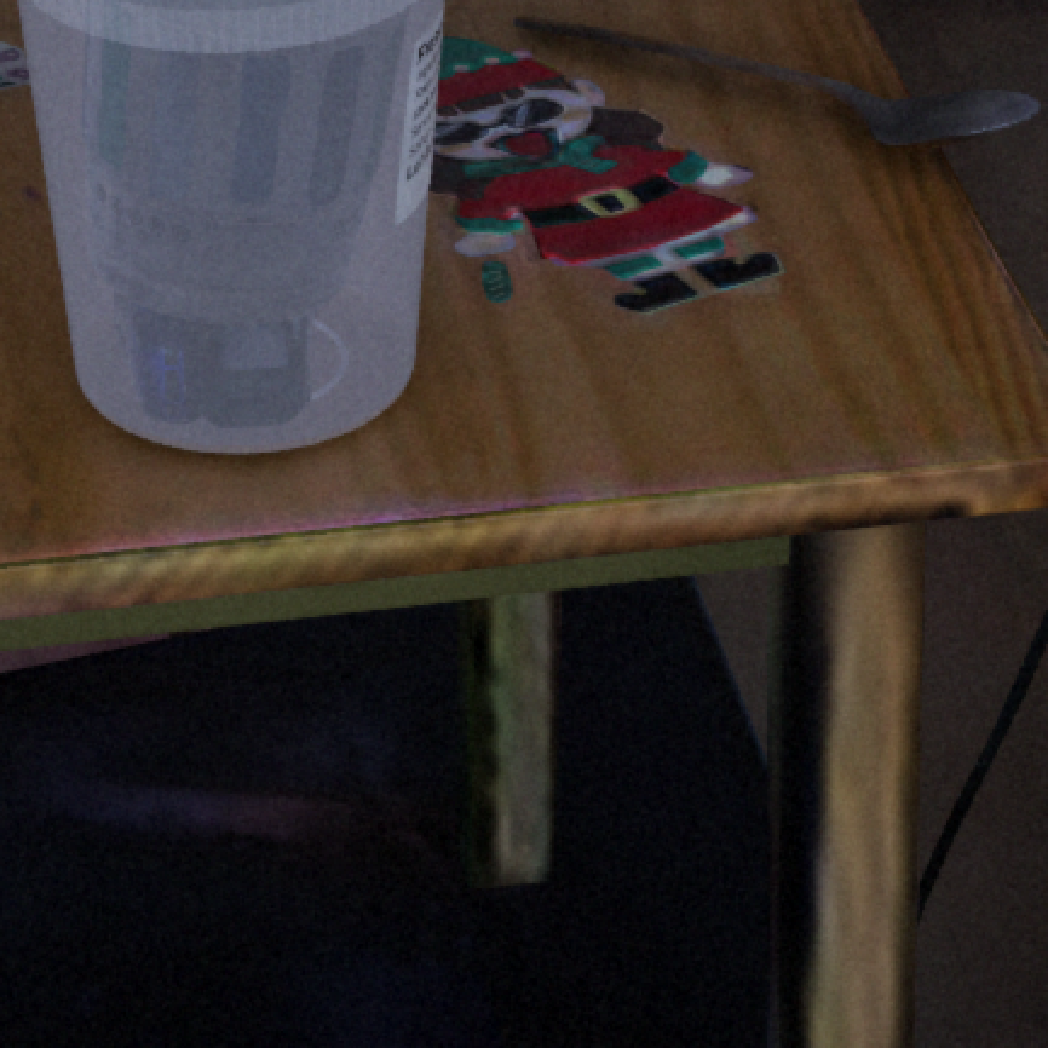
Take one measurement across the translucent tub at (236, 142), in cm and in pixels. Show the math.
Physical size ≈ 9.7 cm
Endpoints: (36, 120), (430, 165)
Apparent size = √((430 − 36)² + (165 − 120)²) = 397 px
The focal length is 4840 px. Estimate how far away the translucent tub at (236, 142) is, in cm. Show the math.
Distance from the camera = focal length × physical size / apparent size = 4840 × 9.7 / 397 = 118.3 cm
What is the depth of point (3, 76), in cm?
137.9
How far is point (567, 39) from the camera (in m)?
1.39
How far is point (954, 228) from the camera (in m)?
1.29
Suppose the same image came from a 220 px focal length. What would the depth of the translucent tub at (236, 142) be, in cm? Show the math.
Distance from the camera = focal length × physical size / apparent size = 220 × 9.7 / 397 = 5.4 cm
